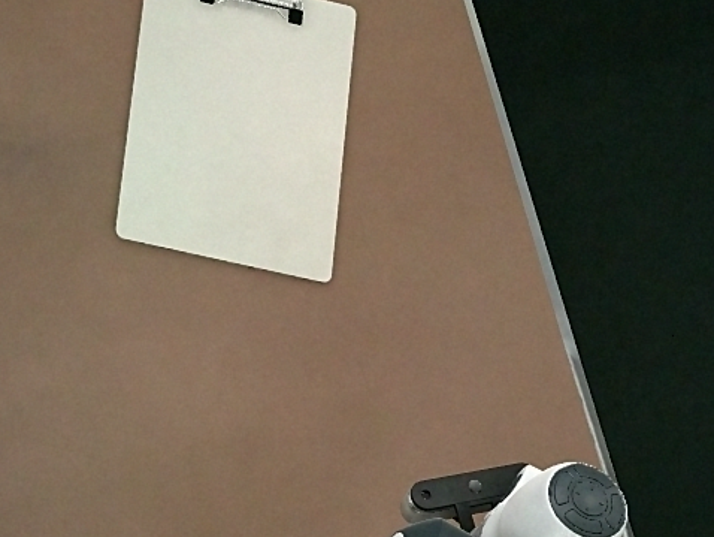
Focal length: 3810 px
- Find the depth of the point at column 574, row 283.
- Close to 4.69 metres.
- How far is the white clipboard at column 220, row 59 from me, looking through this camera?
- Looks like 3.78 metres.
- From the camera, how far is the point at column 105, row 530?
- Roughly 3.55 metres from the viewpoint.
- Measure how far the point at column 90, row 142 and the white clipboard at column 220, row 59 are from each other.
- 0.17 metres
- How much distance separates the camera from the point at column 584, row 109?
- That's 4.79 metres.
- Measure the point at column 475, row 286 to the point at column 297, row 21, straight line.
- My estimate is 0.32 metres.
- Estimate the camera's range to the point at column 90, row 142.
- I'd say 3.70 metres.
